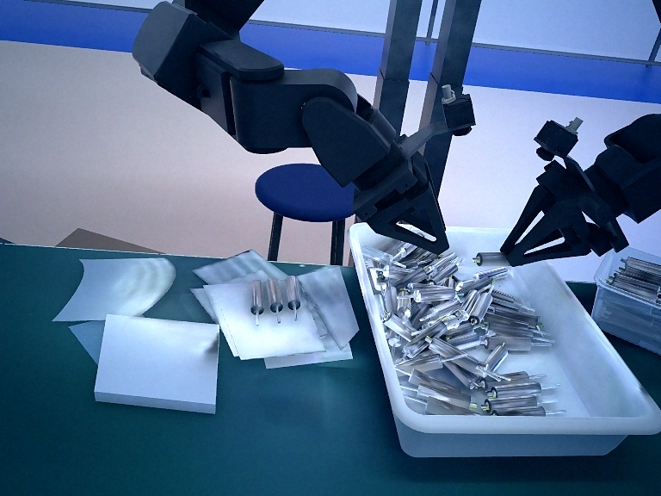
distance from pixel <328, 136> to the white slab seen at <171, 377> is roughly 271 mm
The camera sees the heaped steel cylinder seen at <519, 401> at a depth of 569 mm.
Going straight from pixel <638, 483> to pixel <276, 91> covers 477 mm.
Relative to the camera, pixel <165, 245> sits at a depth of 2119 mm.
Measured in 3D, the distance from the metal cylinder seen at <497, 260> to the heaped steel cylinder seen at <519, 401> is 142 mm.
